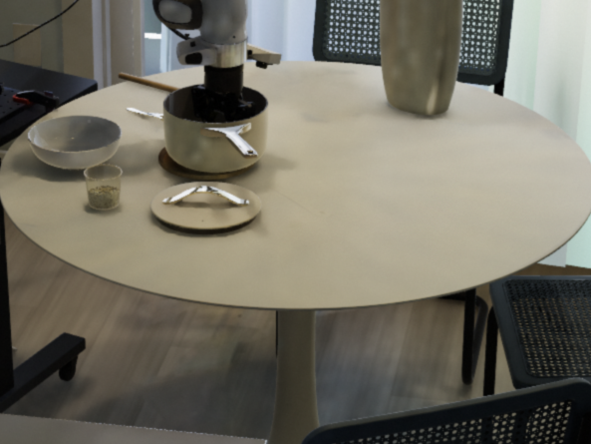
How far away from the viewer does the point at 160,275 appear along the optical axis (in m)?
3.54

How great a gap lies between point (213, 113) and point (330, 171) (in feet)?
0.81

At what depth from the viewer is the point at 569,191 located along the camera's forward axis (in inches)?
152.02

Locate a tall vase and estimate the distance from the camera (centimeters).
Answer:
(420, 15), 407.6 centimeters

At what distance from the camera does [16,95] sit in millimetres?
4226

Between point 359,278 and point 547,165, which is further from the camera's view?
point 547,165

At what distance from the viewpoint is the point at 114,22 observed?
548.4cm

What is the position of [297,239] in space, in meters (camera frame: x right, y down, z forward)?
(0.004, 0.032, 3.665)

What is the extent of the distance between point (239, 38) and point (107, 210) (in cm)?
40.0

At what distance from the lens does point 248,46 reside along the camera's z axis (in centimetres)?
390.9

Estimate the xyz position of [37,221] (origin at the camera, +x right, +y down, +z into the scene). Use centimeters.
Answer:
(-46.5, -0.2, 372.6)

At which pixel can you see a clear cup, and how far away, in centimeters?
[109, 185], 374.6 centimeters

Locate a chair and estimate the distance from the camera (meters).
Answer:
[577, 424], 3.083 meters

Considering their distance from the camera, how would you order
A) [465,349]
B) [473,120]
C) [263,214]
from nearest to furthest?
[263,214] < [473,120] < [465,349]

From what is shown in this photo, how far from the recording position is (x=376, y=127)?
4128 millimetres

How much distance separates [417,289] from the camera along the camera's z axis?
11.471 feet

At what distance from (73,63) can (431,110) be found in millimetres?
1510

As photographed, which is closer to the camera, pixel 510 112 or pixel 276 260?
pixel 276 260

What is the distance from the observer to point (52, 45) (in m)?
5.41

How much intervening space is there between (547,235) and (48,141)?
3.261 feet
